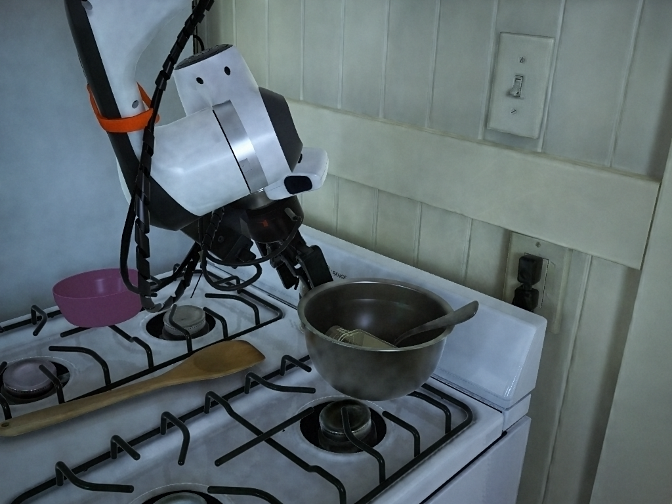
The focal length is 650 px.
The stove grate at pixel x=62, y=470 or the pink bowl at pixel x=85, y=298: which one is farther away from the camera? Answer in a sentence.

Of the stove grate at pixel x=62, y=470 and the pink bowl at pixel x=85, y=298, the more remote from the camera is the pink bowl.

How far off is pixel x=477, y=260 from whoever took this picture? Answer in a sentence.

From where the picture was taken, pixel x=477, y=260 is about 0.894 meters away.

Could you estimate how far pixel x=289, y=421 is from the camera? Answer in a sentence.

Along the camera's viewing axis, pixel x=289, y=421 is 0.691 meters out.

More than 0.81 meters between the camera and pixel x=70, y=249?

yes

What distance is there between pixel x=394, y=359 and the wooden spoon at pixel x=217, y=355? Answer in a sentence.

The distance separating pixel x=394, y=359 and the wooden spoon at pixel x=217, y=355 is roughly 0.266 meters.

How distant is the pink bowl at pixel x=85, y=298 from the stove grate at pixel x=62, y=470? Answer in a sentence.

Taking depth into account, the stove grate at pixel x=62, y=470 and the pink bowl at pixel x=85, y=298 are 0.265 meters apart.

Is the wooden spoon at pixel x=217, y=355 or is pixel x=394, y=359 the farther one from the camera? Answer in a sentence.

Depth comparison of the wooden spoon at pixel x=217, y=355 and pixel x=394, y=359: the farther is the wooden spoon at pixel x=217, y=355.

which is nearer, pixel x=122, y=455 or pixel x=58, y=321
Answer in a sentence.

Of pixel x=58, y=321 and pixel x=122, y=455, the one nearer the lens is pixel x=122, y=455.

